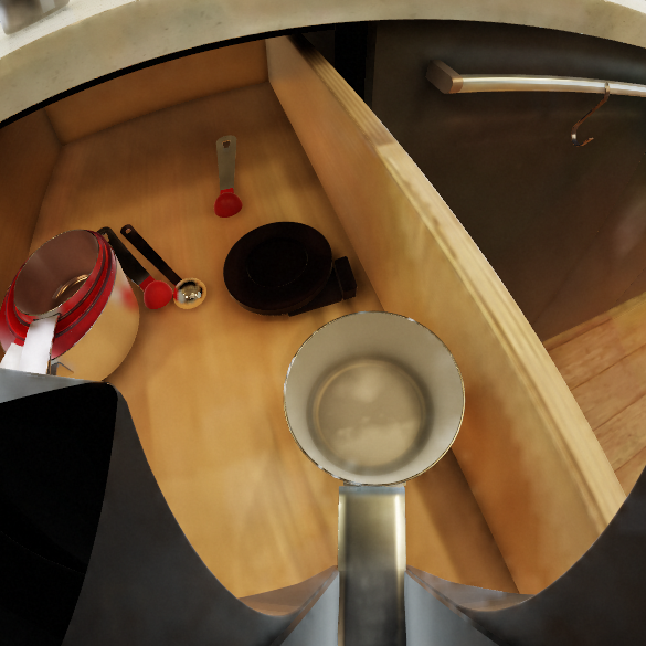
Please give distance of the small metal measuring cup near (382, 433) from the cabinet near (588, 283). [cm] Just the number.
77.4
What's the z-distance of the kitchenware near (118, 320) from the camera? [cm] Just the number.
18.5
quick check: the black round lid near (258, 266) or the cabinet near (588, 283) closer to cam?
black round lid
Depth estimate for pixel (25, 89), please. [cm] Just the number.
14.4
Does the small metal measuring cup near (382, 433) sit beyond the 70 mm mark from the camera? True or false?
true
